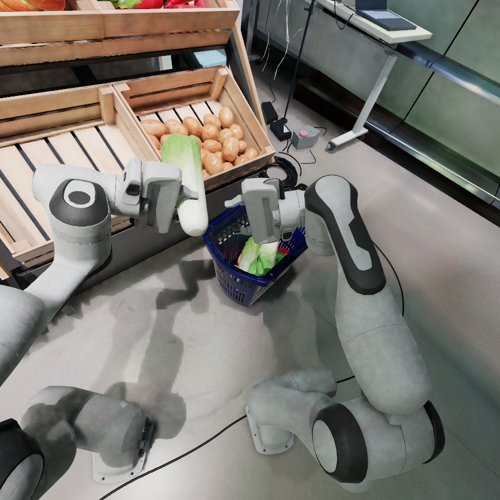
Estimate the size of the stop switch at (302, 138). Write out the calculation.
Physical span ≈ 22.7 cm
Edges: (292, 142), (320, 132)
Span in the image = √((320 − 292)² + (142 − 132)²) = 30 px
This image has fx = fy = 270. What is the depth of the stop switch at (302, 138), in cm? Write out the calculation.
Distance = focal length × physical span / span in the image = 270 × 22.7 / 30 = 204.3 cm
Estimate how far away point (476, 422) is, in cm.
114.5
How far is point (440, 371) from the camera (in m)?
1.238
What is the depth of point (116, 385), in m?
0.958
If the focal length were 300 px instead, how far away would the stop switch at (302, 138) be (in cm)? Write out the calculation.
Distance = focal length × physical span / span in the image = 300 × 22.7 / 30 = 227.0 cm
